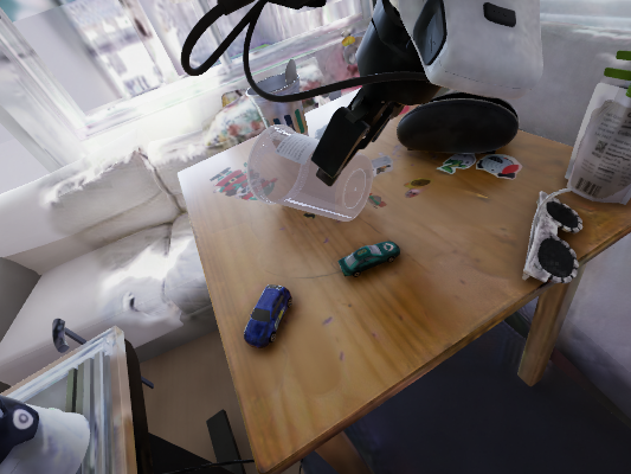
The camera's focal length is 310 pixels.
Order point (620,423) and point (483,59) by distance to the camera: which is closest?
point (483,59)
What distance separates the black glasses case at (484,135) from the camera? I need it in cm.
~40.5 cm
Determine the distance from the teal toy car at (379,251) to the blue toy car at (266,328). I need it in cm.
~14.4 cm
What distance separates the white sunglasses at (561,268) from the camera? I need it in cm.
~28.0 cm
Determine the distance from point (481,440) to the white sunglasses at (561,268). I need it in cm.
~54.5 cm
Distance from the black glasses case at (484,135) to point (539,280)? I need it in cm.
~21.0 cm
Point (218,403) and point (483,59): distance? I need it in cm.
~142.9 cm
